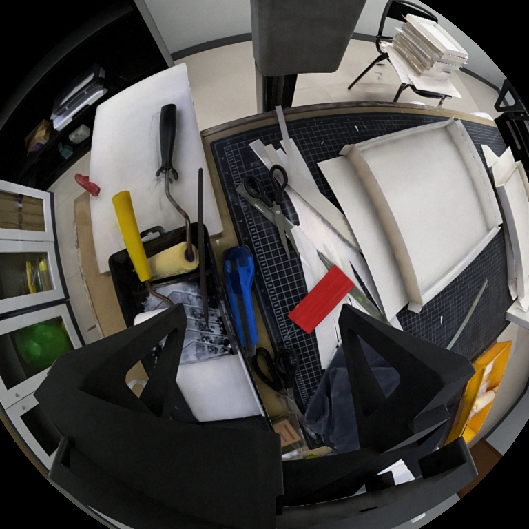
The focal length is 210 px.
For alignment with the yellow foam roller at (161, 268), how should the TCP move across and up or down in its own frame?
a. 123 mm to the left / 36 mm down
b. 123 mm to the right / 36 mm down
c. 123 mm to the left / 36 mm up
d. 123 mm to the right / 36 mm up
a

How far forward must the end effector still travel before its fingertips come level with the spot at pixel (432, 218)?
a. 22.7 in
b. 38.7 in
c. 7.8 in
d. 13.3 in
c

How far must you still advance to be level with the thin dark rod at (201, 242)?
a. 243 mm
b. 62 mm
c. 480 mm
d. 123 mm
d

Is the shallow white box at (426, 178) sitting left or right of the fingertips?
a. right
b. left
a

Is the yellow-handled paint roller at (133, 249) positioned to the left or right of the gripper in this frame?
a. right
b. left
b

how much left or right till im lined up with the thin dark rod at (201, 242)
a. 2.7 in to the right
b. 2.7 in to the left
b

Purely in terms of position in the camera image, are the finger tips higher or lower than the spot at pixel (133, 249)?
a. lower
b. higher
a

